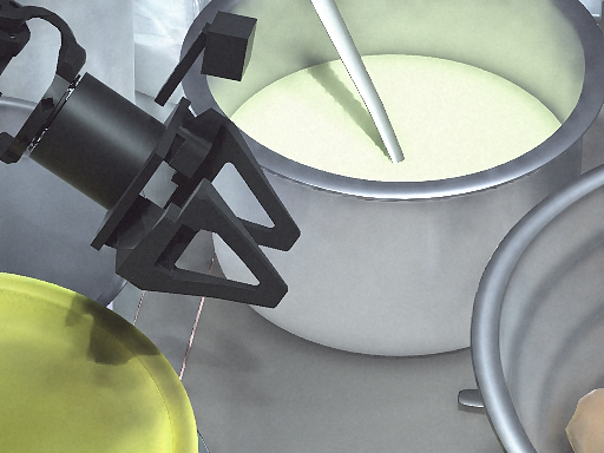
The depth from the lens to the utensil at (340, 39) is 1.50 m.
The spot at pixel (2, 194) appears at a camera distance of 1.42 m.
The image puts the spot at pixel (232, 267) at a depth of 1.47 m.
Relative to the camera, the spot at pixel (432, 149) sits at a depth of 1.50 m.
